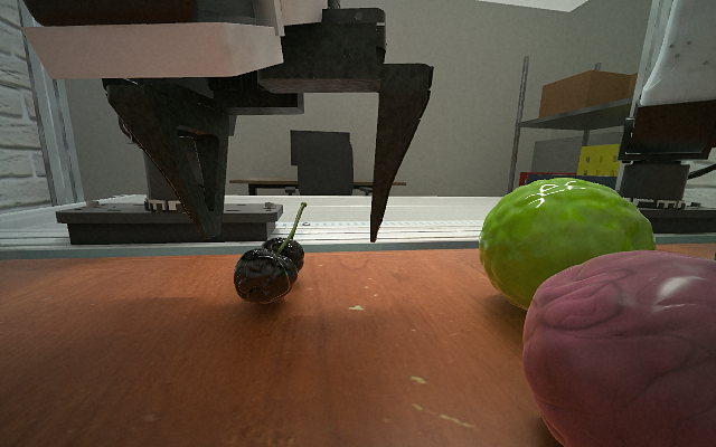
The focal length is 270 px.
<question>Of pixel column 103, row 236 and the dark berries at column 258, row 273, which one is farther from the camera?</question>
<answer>Pixel column 103, row 236.</answer>
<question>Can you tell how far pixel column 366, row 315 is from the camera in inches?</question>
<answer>Approx. 5.6 inches.</answer>
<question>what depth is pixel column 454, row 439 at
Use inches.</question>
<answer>Approx. 3.0 inches.</answer>
